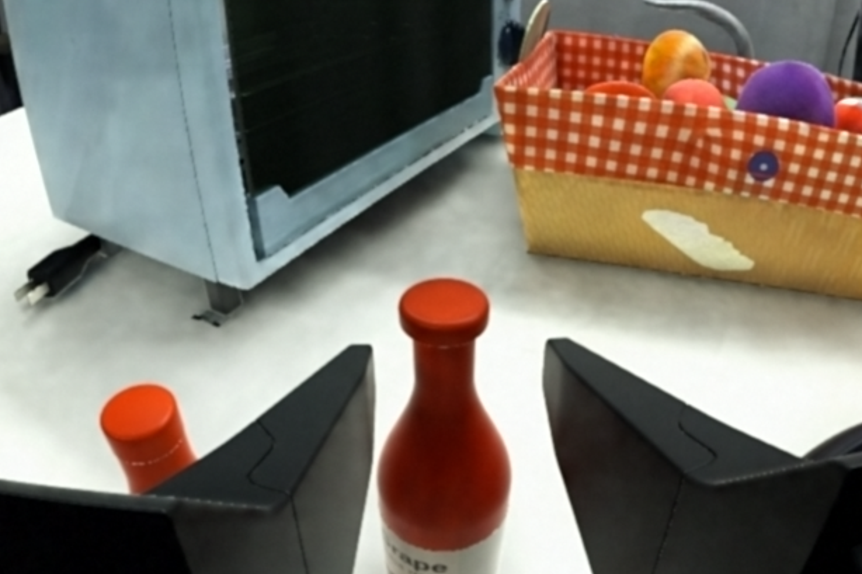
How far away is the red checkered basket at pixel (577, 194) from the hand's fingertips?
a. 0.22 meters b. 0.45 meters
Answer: a. 0.22 meters
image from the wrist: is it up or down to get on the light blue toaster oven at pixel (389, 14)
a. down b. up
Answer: b. up
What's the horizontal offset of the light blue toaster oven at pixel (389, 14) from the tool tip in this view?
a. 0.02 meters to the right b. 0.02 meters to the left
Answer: b. 0.02 meters to the left
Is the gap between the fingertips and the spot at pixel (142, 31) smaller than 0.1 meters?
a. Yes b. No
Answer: b. No
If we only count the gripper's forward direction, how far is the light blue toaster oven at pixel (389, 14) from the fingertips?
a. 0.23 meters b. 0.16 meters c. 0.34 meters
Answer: a. 0.23 meters
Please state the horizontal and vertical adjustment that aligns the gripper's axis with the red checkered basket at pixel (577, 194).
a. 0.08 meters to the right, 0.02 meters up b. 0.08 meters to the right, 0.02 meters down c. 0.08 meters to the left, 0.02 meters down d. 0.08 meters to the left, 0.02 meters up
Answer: b. 0.08 meters to the right, 0.02 meters down
